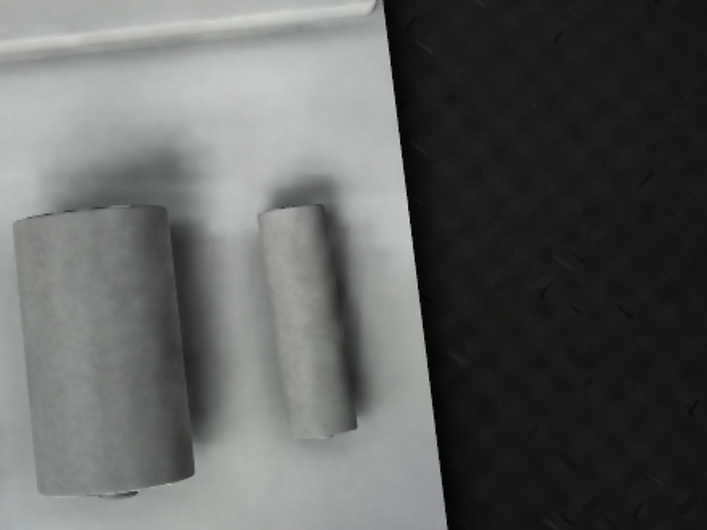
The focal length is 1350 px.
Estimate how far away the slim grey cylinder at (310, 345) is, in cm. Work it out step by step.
Physical size ≈ 5.0 cm
Opposite edges: (290, 207), (324, 438)
Size in the image = √((324 - 290)² + (438 - 207)²) = 233 px
Depth = focal length × physical size / size in the image = 1350 × 5.0 / 233 = 29.0 cm
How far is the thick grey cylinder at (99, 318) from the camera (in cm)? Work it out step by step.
Physical size ≈ 5.8 cm
Opposite edges: (89, 209), (118, 499)
Size in the image = √((118 - 89)² + (499 - 209)²) = 291 px
Depth = focal length × physical size / size in the image = 1350 × 5.8 / 291 = 26.9 cm
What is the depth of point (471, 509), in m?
0.309
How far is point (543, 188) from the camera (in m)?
0.316
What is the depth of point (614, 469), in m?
0.310
